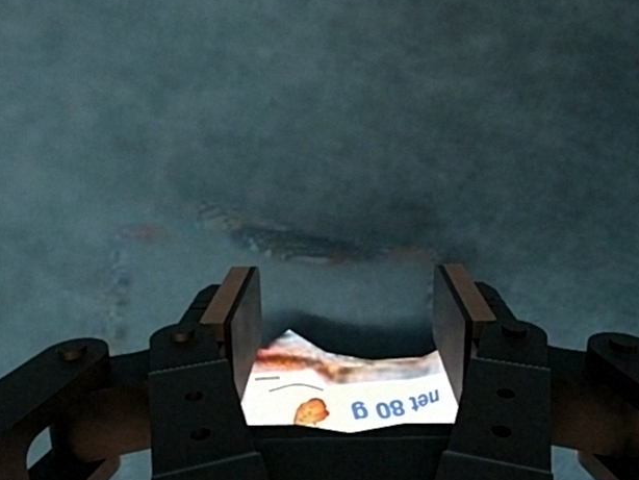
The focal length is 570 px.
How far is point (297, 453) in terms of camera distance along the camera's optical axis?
80 mm

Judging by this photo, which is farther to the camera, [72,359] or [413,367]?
[413,367]

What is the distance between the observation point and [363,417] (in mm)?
196

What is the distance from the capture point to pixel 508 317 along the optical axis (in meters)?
0.128

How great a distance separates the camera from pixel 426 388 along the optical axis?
0.635 ft

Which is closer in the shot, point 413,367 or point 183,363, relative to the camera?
point 183,363

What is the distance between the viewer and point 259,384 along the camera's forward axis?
0.195m

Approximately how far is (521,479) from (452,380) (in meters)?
0.071

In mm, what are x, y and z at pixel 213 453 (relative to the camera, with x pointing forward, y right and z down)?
(72, -13, 26)

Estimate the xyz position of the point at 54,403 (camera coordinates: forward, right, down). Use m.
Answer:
(0.095, -0.042, 0.026)

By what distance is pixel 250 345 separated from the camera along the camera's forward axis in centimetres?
14.2

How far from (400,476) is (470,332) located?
0.049 meters

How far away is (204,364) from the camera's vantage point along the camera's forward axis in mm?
92

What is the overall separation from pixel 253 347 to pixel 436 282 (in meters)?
0.050

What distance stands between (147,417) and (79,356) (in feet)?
0.054

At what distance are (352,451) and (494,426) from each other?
20mm

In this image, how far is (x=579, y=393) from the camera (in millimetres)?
103

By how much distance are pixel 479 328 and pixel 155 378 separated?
0.064m

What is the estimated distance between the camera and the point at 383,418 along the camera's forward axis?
195 mm

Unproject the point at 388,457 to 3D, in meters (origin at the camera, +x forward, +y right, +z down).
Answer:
(0.079, 0.009, 0.029)
